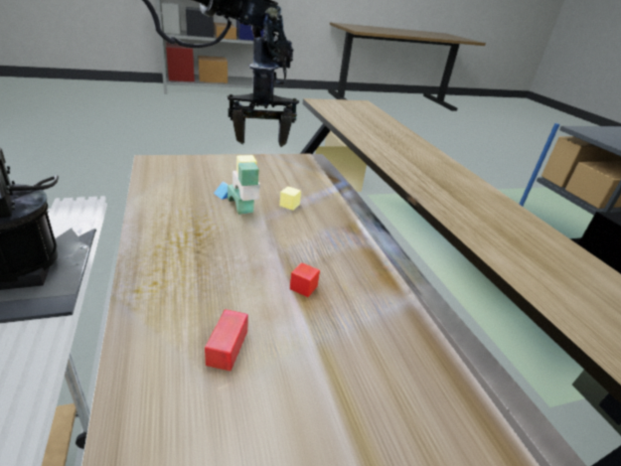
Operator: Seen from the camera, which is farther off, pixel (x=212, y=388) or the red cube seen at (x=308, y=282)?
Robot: The red cube seen at (x=308, y=282).
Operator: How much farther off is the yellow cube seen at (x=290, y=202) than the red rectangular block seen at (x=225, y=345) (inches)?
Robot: Approximately 12.3 in.
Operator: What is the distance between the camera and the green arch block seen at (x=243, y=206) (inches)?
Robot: Approximately 27.6 in.
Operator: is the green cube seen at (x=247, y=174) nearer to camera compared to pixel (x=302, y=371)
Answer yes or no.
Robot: No.
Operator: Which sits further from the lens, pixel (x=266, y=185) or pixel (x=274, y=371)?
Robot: Pixel (x=266, y=185).
